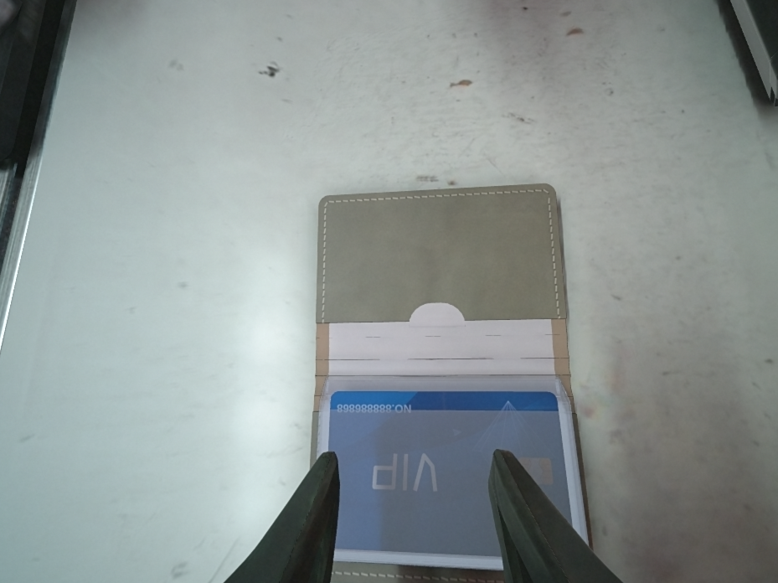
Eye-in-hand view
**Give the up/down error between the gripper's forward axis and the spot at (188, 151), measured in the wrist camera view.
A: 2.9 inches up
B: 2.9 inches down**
A

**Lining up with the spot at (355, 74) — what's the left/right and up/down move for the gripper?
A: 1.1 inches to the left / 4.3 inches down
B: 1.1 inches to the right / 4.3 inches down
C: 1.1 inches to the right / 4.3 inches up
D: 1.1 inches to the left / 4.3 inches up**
D

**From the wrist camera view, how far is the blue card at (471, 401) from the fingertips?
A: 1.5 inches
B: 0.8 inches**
A

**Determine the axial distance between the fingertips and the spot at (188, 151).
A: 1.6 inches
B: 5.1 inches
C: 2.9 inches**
B

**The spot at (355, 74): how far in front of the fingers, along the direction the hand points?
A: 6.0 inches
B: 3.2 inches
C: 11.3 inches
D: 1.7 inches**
A

